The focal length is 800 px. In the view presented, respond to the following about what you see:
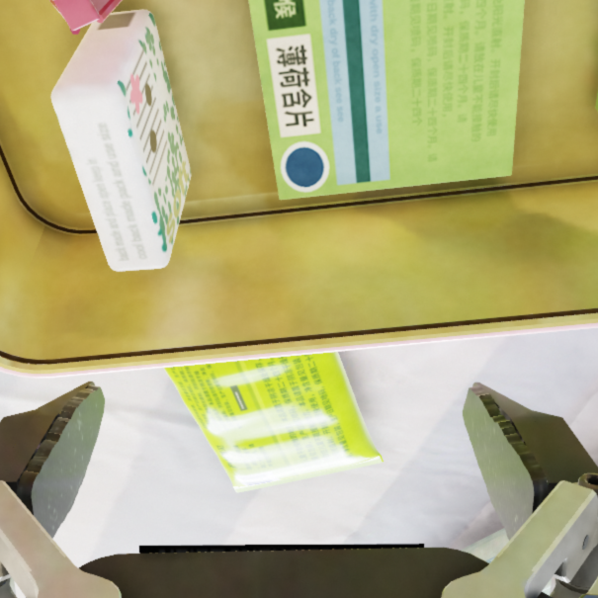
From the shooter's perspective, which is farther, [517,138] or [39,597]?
[517,138]

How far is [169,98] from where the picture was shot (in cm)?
23.7

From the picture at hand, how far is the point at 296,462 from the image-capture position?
0.335 metres

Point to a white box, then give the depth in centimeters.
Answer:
[120,115], 19.3 centimeters

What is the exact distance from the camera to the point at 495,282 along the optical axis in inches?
9.16

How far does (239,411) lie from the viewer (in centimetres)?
31.0

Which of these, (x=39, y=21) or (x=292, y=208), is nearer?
(x=39, y=21)

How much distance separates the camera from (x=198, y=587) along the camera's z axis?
0.114 meters

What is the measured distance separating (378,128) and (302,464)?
6.46 inches

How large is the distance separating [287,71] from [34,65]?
0.260 ft

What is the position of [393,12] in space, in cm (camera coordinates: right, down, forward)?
(2.4, -7.3, 20.3)

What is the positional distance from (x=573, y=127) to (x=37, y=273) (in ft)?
0.581

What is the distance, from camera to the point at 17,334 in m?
0.234

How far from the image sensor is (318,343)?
22.0 centimetres

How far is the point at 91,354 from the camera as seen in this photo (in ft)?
0.752

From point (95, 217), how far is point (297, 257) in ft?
0.220

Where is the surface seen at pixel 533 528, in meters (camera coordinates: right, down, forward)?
(0.034, 0.034, 0.117)

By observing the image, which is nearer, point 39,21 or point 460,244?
point 39,21
